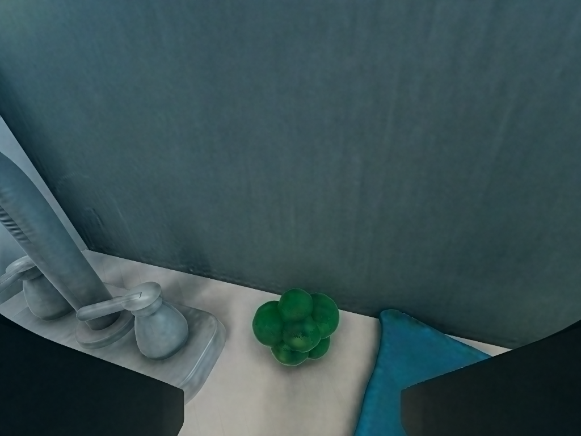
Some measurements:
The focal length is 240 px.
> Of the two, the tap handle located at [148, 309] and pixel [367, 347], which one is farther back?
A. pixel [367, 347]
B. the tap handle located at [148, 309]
A. pixel [367, 347]
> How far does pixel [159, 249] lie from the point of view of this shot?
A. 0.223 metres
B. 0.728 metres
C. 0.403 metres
A. 0.223 metres
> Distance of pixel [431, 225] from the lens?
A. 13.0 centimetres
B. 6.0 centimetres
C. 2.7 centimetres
A. 13.0 centimetres
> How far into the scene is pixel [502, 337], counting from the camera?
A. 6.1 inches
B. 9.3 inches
A. 6.1 inches
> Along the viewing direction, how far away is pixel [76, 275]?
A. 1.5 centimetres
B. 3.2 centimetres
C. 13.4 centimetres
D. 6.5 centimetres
C. 13.4 centimetres
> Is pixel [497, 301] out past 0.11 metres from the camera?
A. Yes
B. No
A. Yes
